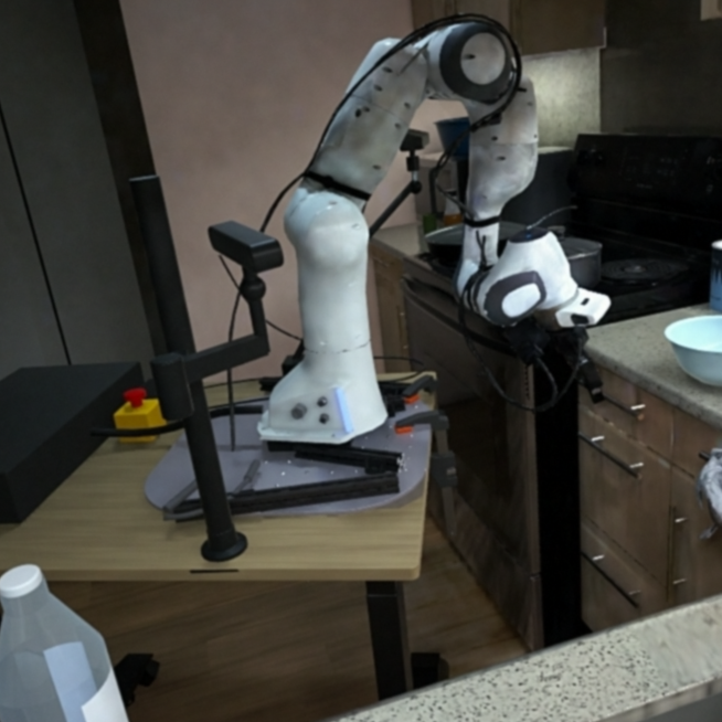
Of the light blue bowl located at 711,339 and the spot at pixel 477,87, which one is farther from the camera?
light blue bowl located at 711,339
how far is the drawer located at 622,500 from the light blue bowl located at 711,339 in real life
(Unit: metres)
0.40
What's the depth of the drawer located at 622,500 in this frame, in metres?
1.49
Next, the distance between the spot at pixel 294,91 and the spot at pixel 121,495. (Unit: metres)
2.02
